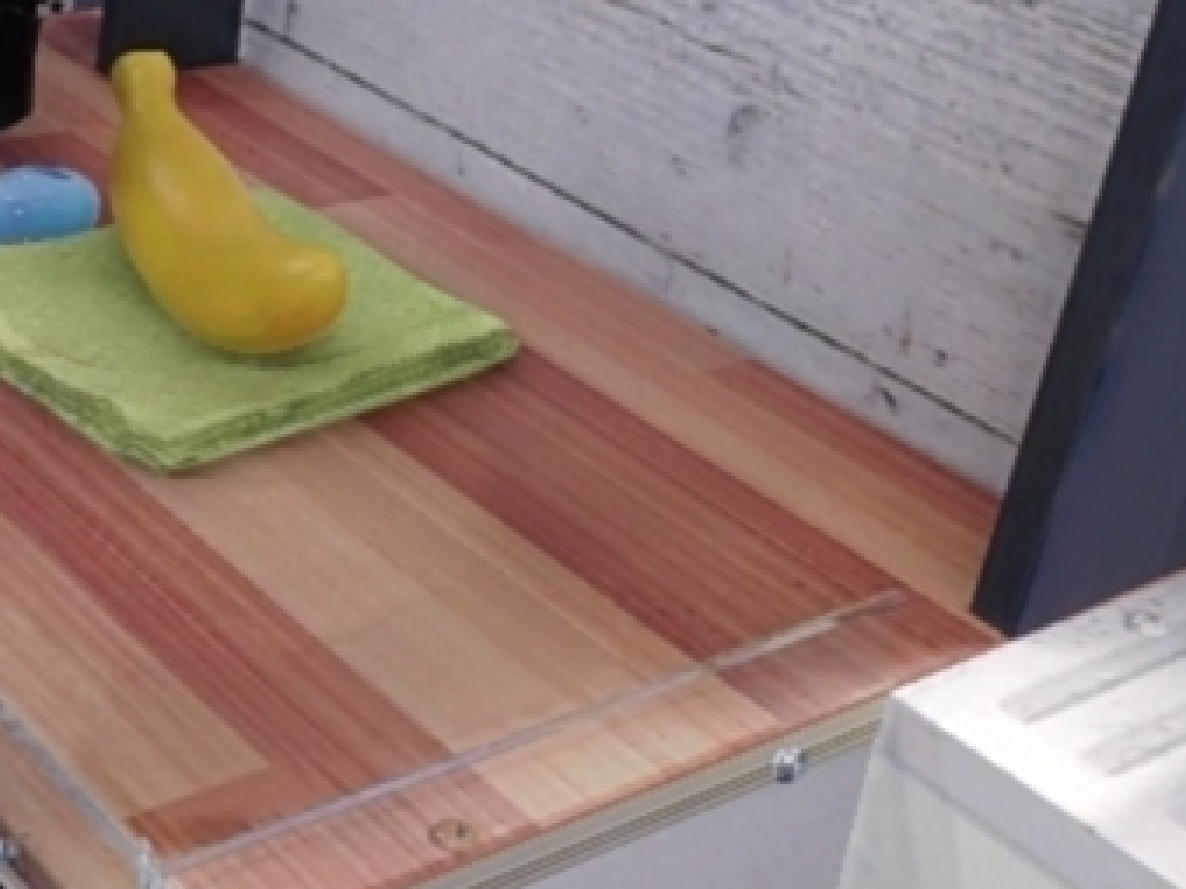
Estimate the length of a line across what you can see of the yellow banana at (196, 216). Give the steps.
Real span ≈ 3.1 cm
Opposite edges: (137, 268), (240, 179)
Span in pixels = √((240 − 137)² + (268 − 179)²) = 136 px
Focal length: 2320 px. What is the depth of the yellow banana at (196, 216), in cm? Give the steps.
Depth = focal length × real span ÷ span in pixels = 2320 × 3.1 ÷ 136 = 52.9 cm
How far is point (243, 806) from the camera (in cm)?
37.9
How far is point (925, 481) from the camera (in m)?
0.505
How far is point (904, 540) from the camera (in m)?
0.480
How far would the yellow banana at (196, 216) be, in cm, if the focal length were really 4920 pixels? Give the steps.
Depth = focal length × real span ÷ span in pixels = 4920 × 3.1 ÷ 136 = 112.1 cm
